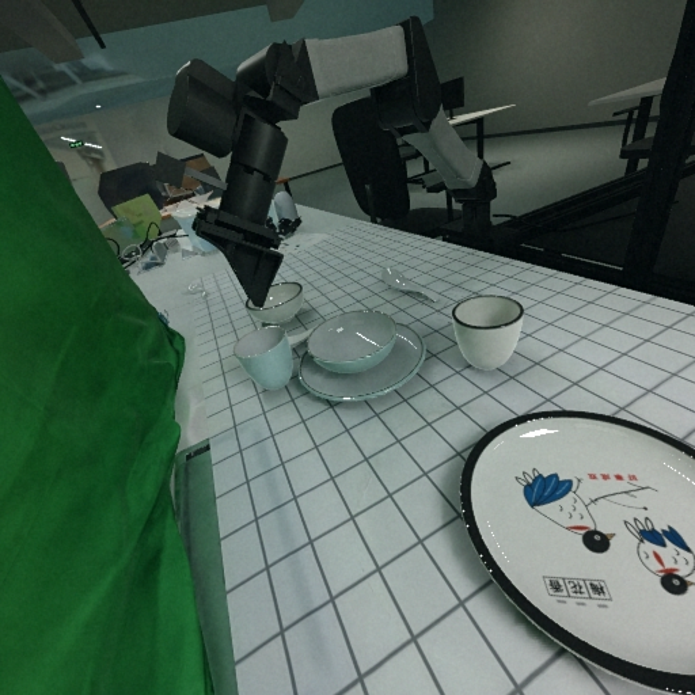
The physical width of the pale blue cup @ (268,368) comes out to 6.6 centimeters.
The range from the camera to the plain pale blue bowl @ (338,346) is 49.3 centimeters.
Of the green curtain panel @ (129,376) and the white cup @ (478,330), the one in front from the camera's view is the white cup.
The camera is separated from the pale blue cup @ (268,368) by 43.0 centimeters.
